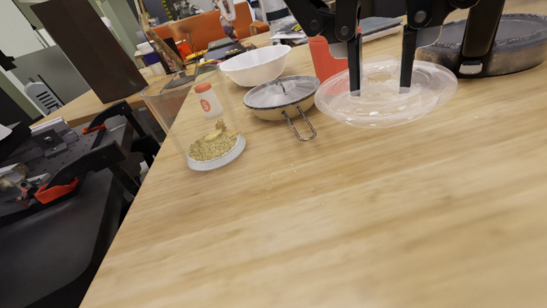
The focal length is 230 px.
[request] How far is the silver pan lid @ (287, 94) from me, looking through this camera?
[reply] ~33.2 cm
[request] Between the clear lid @ (382, 93) and the dark brown panel @ (105, 69), what's the distance?
[reply] ~120.8 cm
[request] Looking at this photo, is the clear lid @ (382, 93) farther from the camera than the clear container @ (208, 103)? Return a boolean.
[reply] False
[request] So how far is the silver pan lid @ (287, 94) from the clear container @ (208, 103)?
[reply] ~13.2 cm
[request] Camera-to-white bowl @ (251, 67) range?
[reply] ~43.4 cm
[request] How far away does the dark brown panel @ (105, 69) sit from the point where this was shot?
[reply] ~102.4 cm
[request] What's the depth of the surface at (72, 240) in this frame?
[reply] ~23.8 cm
